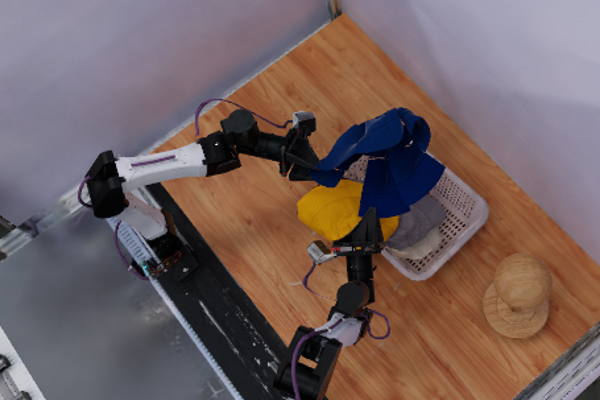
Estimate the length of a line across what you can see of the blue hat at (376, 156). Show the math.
Actual size ≈ 22.0 cm
Opposite edges: (348, 128), (419, 199)
Size in pixels = sqrt((419 - 348)^2 + (199 - 128)^2) = 100 px
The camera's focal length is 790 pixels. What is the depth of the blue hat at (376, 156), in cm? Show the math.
Distance = focal length * actual size / size in pixels = 790 * 22.0 / 100 = 173.8 cm
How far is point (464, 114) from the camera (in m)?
2.03
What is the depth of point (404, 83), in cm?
218.1
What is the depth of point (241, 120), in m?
1.65
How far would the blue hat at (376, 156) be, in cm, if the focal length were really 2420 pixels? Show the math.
Distance = focal length * actual size / size in pixels = 2420 * 22.0 / 100 = 532.4 cm
